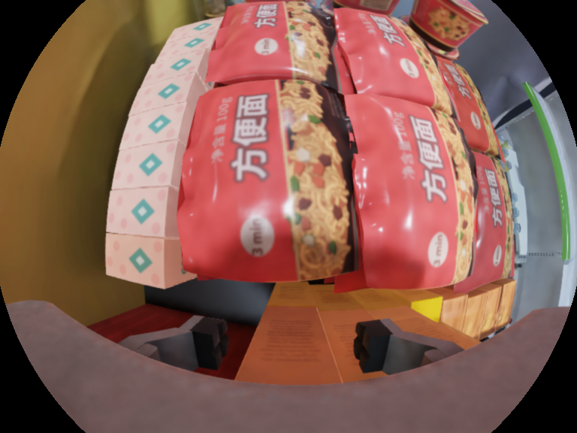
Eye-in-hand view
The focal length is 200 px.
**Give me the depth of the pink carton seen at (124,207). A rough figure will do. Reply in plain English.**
From the lens, the pink carton seen at (124,207) is about 7 inches away.

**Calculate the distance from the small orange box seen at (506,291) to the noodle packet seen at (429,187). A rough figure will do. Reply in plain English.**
The distance separating the small orange box seen at (506,291) and the noodle packet seen at (429,187) is roughly 9 inches.

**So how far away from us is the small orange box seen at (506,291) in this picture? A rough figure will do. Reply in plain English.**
The estimated depth of the small orange box seen at (506,291) from the camera is 6 inches.

